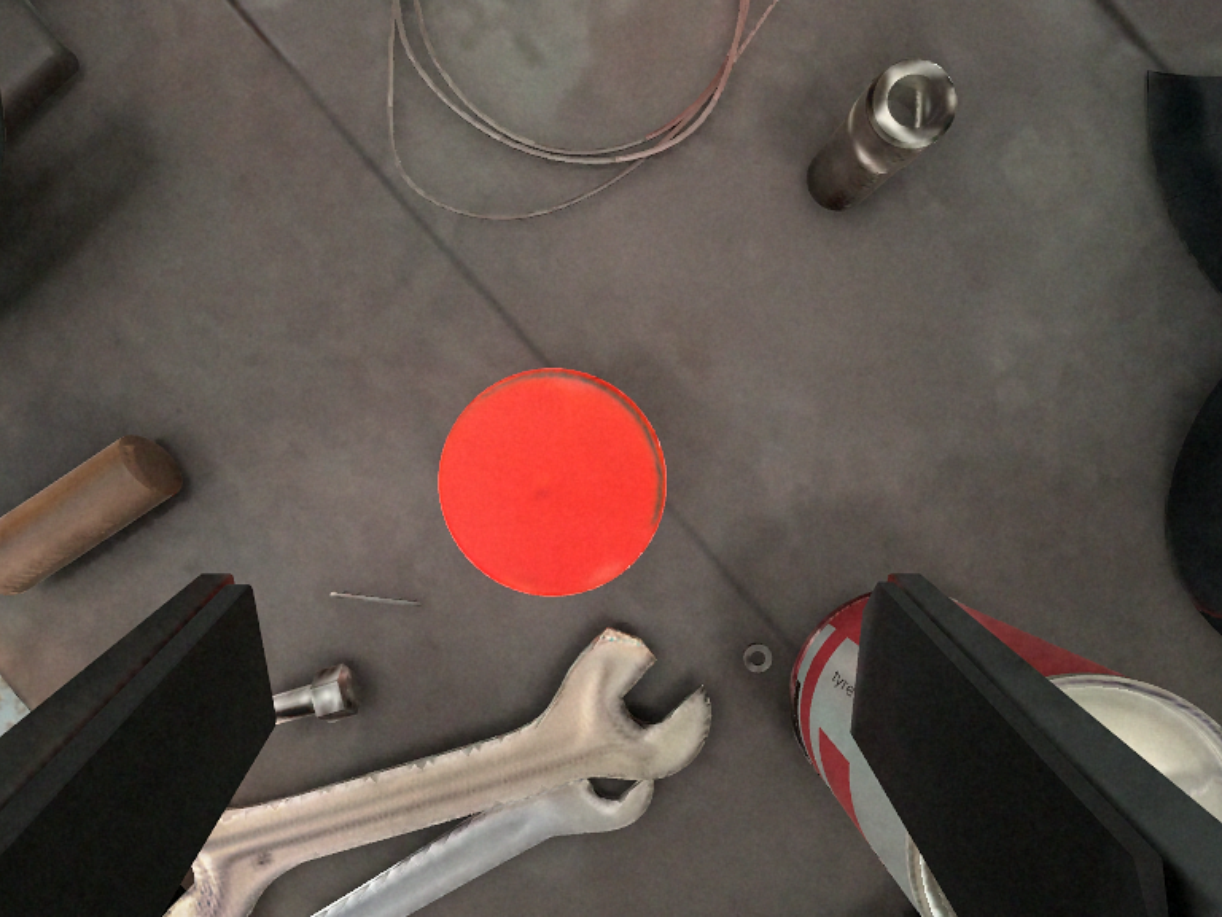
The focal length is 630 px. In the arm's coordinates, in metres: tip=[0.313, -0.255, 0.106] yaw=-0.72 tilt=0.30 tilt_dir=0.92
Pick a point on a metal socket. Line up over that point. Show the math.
Metal socket: at (867, 142)
Where the gripper would land: (568, 560)
Error right in the picture ≈ 0.074 m
Error up in the picture ≈ 0.104 m
Picture right, in the arm's axes = (cos(yaw), sin(yaw)) = (cos(-0.72), sin(-0.72)) = (0.752, -0.659)
Picture up, in the arm's axes = (-sin(yaw), cos(yaw)) = (0.659, 0.752)
Move = error right × picture right + error up × picture up = 0.074 × (0.752, -0.659) + 0.104 × (0.659, 0.752) = (0.124, 0.029) m
Target = tip + move = (0.313, -0.255) + (0.124, 0.029) = (0.437, -0.226) m
Distance to move = √(0.124² + 0.029²) = 0.127 m
Lined up to begin with (within 0.02 m)? 0.127 ≥ 0.02, so no
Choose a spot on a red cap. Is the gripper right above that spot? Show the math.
Red cap: at (537, 446)
Where the gripper would land: (568, 560)
Error right in the picture ≈ -0.008 m
Error up in the picture ≈ 0.027 m
Picture right, in the arm's axes = (cos(yaw), sin(yaw)) = (cos(-0.72), sin(-0.72)) = (0.752, -0.659)
Picture up, in the arm's axes = (-sin(yaw), cos(yaw)) = (0.659, 0.752)
Move = error right × picture right + error up × picture up = -0.008 × (0.752, -0.659) + 0.027 × (0.659, 0.752) = (0.012, 0.026) m
Target = tip + move = (0.313, -0.255) + (0.012, 0.026) = (0.325, -0.229) m
Distance to move = √(0.012² + 0.026²) = 0.029 m
Lined up (within 0.02 m)? 0.029 ≥ 0.02, so no
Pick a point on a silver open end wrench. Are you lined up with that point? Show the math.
Silver open end wrench: at (486, 828)
Where the gripper would land: (568, 560)
Error right in the picture ≈ -0.028 m
Error up in the picture ≈ -0.096 m
Picture right, in the arm's axes = (cos(yaw), sin(yaw)) = (cos(-0.72), sin(-0.72)) = (0.752, -0.659)
Picture up, in the arm's axes = (-sin(yaw), cos(yaw)) = (0.659, 0.752)
Move = error right × picture right + error up × picture up = -0.028 × (0.752, -0.659) + (-0.096) × (0.659, 0.752) = (-0.084, -0.054) m
Target = tip + move = (0.313, -0.255) + (-0.084, -0.054) = (0.229, -0.309) m
Distance to move = √((-0.084)² + (-0.054)²) = 0.100 m
Lined up (within 0.02 m)? 0.100 ≥ 0.02, so no
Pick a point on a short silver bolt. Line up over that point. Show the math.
Short silver bolt: at (319, 698)
Where the gripper would land: (568, 560)
Error right in the picture ≈ -0.077 m
Error up in the picture ≈ -0.050 m
Picture right, in the arm's axes = (cos(yaw), sin(yaw)) = (cos(-0.72), sin(-0.72)) = (0.752, -0.659)
Picture up, in the arm's axes = (-sin(yaw), cos(yaw)) = (0.659, 0.752)
Move = error right × picture right + error up × picture up = -0.077 × (0.752, -0.659) + (-0.050) × (0.659, 0.752) = (-0.091, 0.013) m
Target = tip + move = (0.313, -0.255) + (-0.091, 0.013) = (0.222, -0.242) m
Distance to move = √((-0.091)² + 0.013²) = 0.092 m
Lined up to begin with (within 0.02 m)? 0.092 ≥ 0.02, so no
